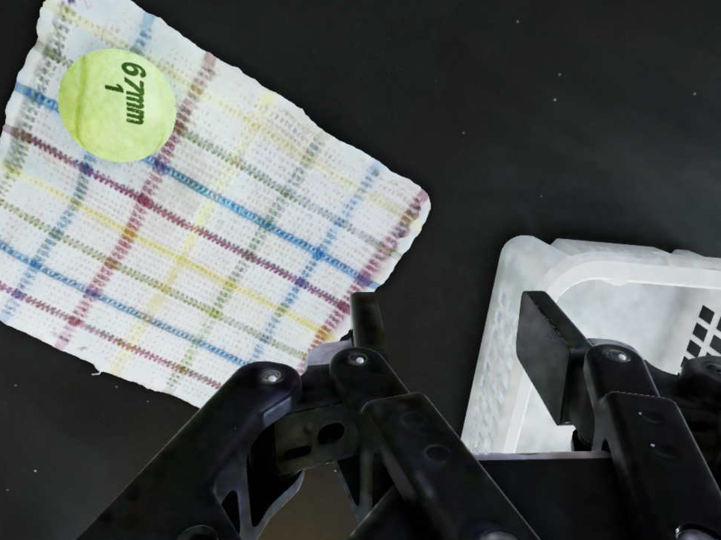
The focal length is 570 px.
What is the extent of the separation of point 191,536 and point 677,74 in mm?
450

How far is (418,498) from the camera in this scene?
7.9 cm

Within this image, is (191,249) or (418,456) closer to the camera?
(418,456)

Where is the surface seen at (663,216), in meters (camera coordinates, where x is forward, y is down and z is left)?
(0.447, -0.042, -0.236)

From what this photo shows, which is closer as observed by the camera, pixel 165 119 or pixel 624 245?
pixel 165 119

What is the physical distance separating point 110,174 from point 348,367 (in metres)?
0.34

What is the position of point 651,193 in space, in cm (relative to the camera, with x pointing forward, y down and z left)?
(43.9, -5.8, -22.2)

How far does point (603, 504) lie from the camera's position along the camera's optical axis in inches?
3.37

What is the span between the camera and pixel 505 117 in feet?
1.34

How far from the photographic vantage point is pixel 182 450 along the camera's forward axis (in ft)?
0.30

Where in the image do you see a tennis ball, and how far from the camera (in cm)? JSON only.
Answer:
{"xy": [120, 95], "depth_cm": 31.9}

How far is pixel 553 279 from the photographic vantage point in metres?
0.33

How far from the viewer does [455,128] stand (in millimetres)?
407

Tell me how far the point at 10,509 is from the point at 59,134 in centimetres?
33.9

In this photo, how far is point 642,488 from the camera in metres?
0.08

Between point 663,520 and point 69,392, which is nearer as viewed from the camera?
point 663,520

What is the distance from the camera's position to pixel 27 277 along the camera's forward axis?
41.7 centimetres

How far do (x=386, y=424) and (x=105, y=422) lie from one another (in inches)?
17.68
